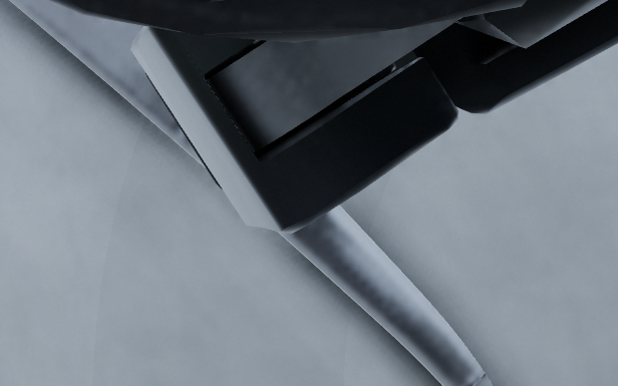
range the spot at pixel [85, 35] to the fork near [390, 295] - 0.059 meters
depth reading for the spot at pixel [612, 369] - 0.454 meters
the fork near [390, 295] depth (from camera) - 0.431 meters
